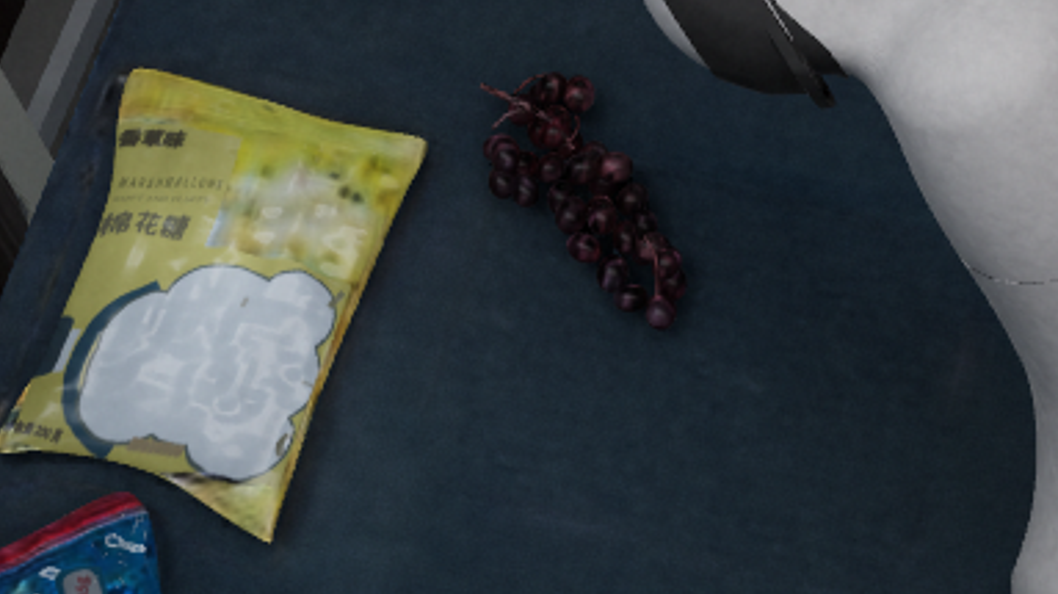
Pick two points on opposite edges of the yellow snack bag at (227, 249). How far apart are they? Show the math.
True size ≈ 22.6 cm
Edges: (147, 471), (280, 105)
Apparent size = √((280 − 147)² + (471 − 105)²) = 389 px
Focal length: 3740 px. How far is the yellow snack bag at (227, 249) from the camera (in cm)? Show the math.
Distance = focal length × true size / apparent size = 3740 × 22.6 / 389 = 217.3 cm
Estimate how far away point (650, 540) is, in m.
2.028
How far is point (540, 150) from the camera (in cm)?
214.8
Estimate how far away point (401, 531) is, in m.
2.059
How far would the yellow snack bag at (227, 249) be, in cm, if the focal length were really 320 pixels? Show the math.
Distance = focal length × true size / apparent size = 320 × 22.6 / 389 = 18.6 cm
